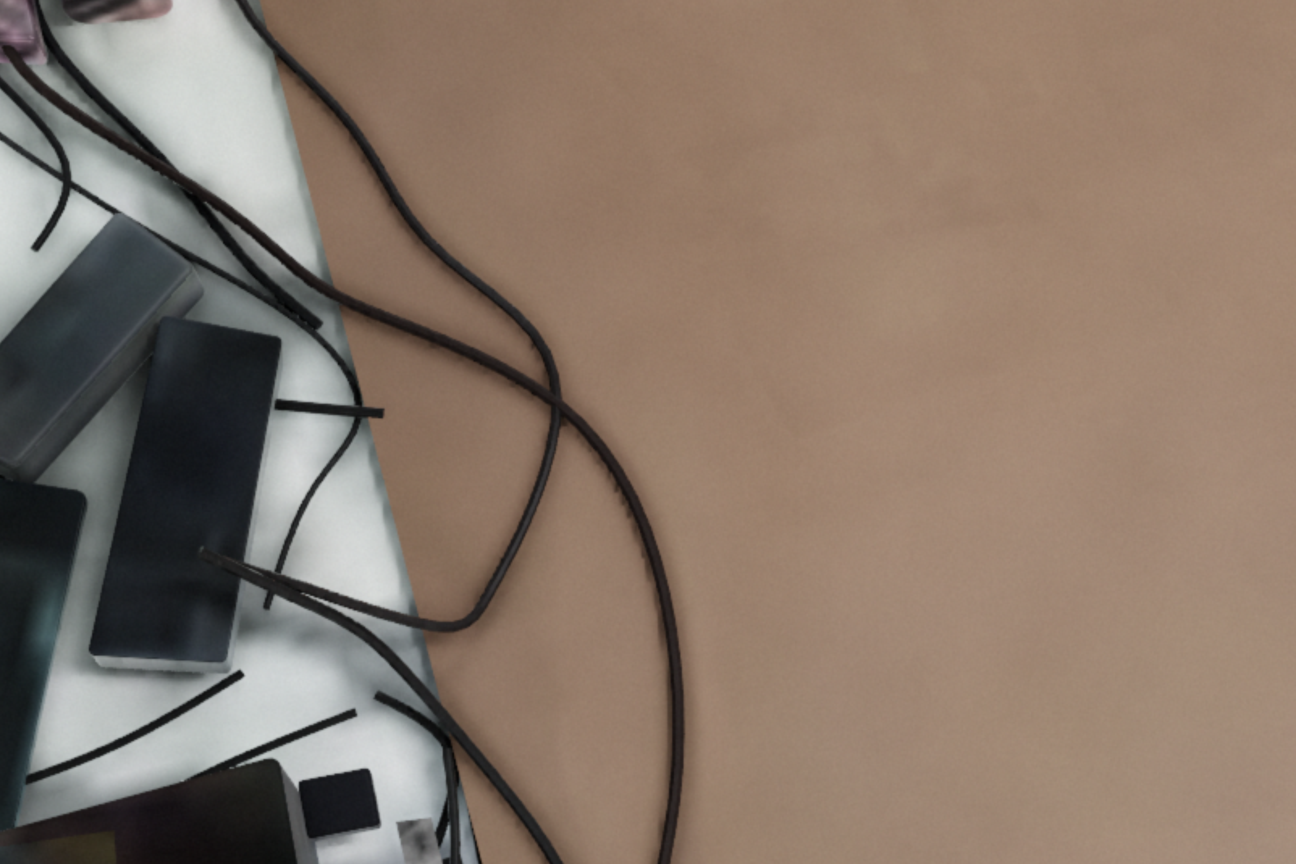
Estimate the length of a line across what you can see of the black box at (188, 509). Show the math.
Physical size ~ 15.8 cm
Endpoints: (158, 670), (223, 326)
Size in pixels = sqrt((223 - 158)**2 + (670 - 326)**2) = 350 px
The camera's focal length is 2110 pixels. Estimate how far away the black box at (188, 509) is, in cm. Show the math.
Depth = focal length * physical size / size in pixels = 2110 * 15.8 / 350 = 95.3 cm
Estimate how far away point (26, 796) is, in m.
0.903
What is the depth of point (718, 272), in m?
0.995
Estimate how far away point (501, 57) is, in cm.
101.8
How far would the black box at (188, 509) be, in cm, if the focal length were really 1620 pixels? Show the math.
Depth = focal length * physical size / size in pixels = 1620 * 15.8 / 350 = 73.1 cm
